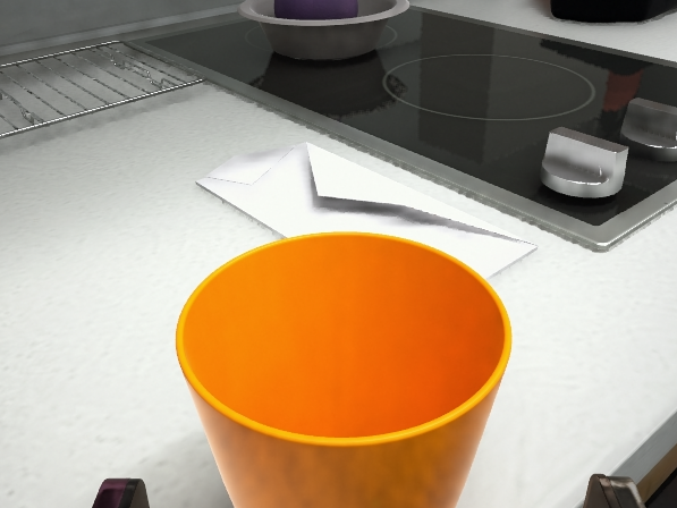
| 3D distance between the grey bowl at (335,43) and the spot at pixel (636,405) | 40.2 cm |
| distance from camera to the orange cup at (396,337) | 19.1 cm |
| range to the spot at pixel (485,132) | 43.3 cm |
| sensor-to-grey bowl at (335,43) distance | 55.1 cm |
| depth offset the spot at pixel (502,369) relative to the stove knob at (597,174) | -20.7 cm |
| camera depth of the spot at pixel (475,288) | 16.5 cm |
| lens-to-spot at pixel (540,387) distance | 24.3 cm |
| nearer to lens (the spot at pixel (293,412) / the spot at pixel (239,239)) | the spot at pixel (293,412) |
